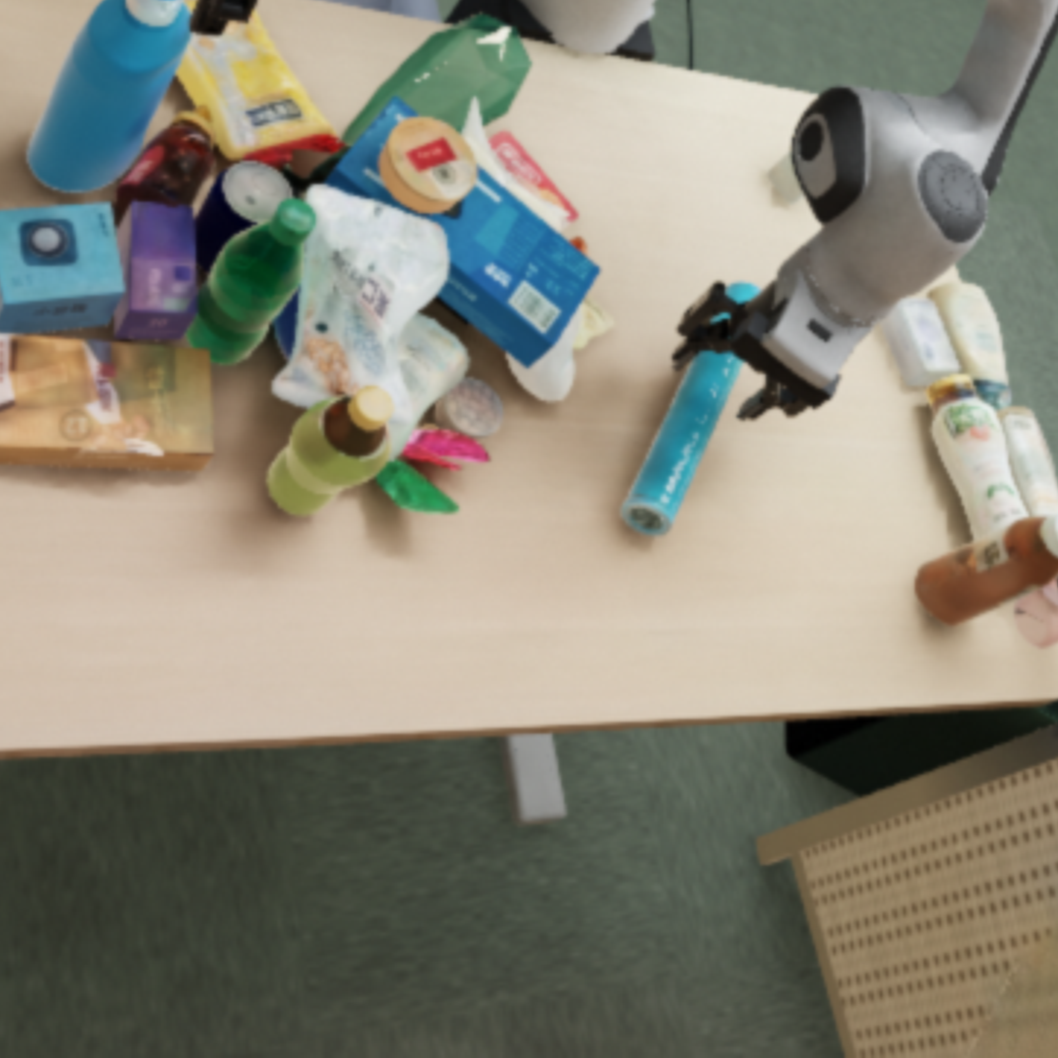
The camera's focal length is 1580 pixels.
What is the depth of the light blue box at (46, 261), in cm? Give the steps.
Real size: about 9.2 cm
Opposite edges: (42, 208), (53, 329)
Size in pixels = sqrt((53 - 42)^2 + (329 - 208)^2) = 121 px
Distance from the camera = focal length * real size / size in pixels = 1580 * 9.2 / 121 = 120.1 cm
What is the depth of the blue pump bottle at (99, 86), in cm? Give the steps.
Real size: about 7.7 cm
Opposite edges: (61, 69), (154, 112)
Size in pixels = sqrt((154 - 61)^2 + (112 - 69)^2) = 102 px
Distance from the camera = focal length * real size / size in pixels = 1580 * 7.7 / 102 = 119.3 cm
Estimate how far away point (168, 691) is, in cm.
112.5
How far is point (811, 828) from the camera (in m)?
2.082
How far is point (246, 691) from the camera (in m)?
1.152
